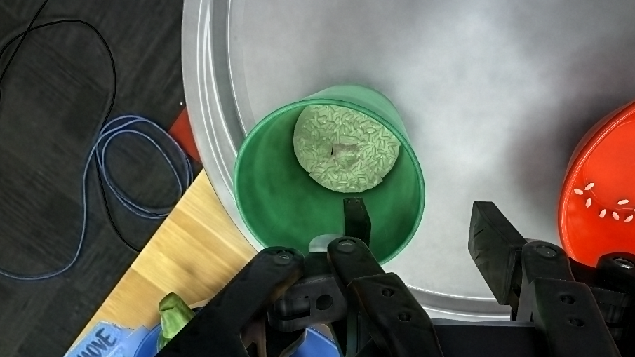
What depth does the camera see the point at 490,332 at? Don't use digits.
Ninety-six millimetres
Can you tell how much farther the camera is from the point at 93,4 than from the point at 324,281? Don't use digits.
Nine hundred one millimetres
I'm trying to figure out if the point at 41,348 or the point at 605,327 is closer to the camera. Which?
The point at 605,327
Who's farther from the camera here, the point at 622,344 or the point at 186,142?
The point at 186,142
